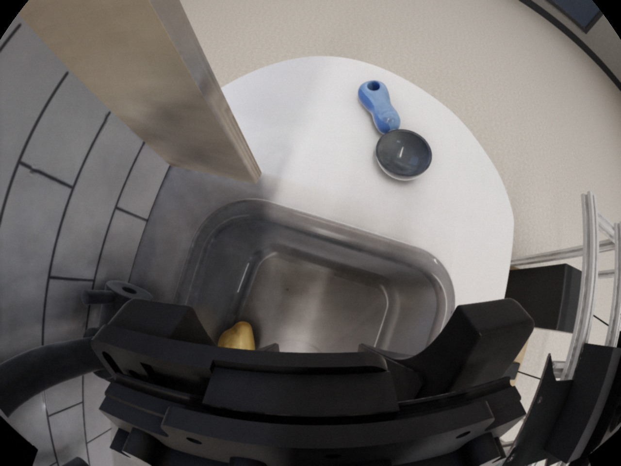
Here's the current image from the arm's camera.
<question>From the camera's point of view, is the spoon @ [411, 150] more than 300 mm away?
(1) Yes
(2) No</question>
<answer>2</answer>
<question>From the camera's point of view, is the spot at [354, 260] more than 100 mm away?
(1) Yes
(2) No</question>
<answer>1</answer>
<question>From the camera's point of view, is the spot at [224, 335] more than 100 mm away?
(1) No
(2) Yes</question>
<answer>2</answer>
